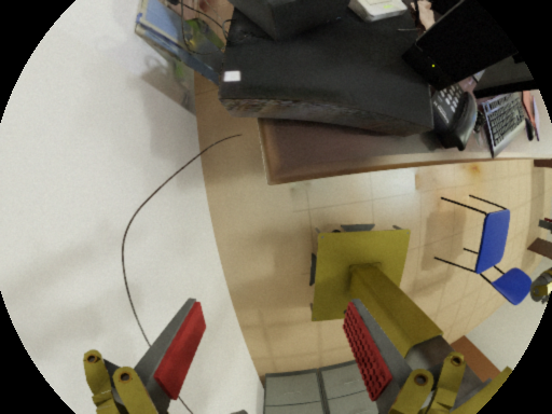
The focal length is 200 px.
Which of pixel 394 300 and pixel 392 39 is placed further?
pixel 394 300

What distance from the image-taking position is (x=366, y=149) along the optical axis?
1.114 feet

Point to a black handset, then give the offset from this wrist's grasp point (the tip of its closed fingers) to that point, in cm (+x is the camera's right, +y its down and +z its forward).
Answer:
(466, 122), offset (40.5, -24.2, 13.9)

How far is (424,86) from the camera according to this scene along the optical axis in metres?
0.226

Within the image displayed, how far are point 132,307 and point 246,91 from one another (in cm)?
54.2

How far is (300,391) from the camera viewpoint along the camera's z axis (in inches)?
42.29

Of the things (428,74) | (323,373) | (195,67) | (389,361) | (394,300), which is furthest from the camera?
(323,373)

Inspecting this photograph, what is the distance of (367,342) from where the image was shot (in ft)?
0.229

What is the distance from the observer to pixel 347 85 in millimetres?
232

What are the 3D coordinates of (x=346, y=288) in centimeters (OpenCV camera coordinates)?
(34.8, 40.1, 88.0)

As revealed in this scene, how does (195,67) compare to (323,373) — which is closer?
(195,67)

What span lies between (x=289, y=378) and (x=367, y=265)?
128.7cm

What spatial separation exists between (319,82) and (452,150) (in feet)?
1.261

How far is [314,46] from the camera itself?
22.2 cm

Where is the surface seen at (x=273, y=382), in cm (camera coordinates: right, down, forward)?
(-2.3, 149.0, 122.6)

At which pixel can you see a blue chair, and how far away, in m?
[492, 240], 0.692 m

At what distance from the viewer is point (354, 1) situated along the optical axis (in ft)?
0.596

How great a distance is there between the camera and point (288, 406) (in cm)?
95.5

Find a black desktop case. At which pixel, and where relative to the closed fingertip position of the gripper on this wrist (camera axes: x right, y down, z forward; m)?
[252, 83], offset (-0.030, -0.230, 0.117)

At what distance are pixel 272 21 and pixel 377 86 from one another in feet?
0.577
